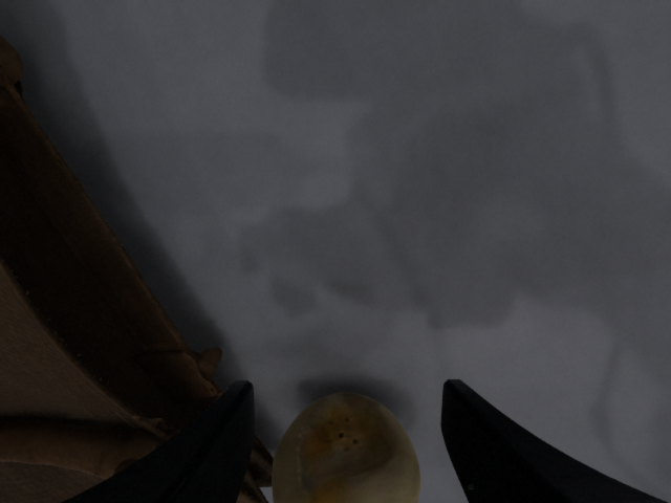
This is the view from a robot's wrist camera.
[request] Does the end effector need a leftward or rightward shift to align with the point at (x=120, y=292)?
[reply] For alignment with the point at (x=120, y=292), the direction of travel is left.
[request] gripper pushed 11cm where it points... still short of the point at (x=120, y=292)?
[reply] no
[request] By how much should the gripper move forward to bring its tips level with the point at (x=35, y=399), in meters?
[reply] The forward offset of the point at (x=35, y=399) from the gripper's fingertips along the tool axis is 0.025m.
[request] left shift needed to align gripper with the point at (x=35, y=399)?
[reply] yes
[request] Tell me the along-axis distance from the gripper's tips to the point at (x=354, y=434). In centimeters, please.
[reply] To be level with the point at (x=354, y=434), the gripper must still advance 3.4cm.
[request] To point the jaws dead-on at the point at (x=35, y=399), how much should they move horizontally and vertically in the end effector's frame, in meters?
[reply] The in-plane displacement from the gripper axis to the point at (x=35, y=399) amounts to 0.140m to the left and 0.015m down.
